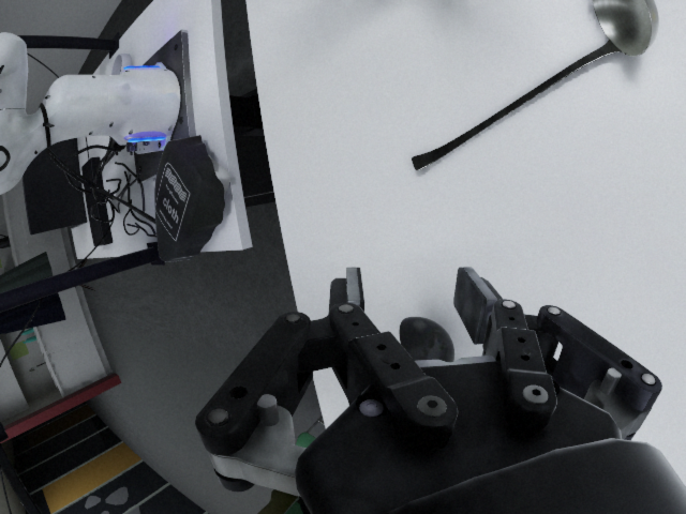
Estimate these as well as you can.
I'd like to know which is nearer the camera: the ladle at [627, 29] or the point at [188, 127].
ladle at [627, 29]
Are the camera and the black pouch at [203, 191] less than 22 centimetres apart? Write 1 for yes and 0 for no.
0
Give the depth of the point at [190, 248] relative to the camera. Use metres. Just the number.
0.575
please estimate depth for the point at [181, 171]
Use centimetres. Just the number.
48.3
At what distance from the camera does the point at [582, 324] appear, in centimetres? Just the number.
10.4
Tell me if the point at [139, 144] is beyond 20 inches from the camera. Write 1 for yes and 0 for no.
1
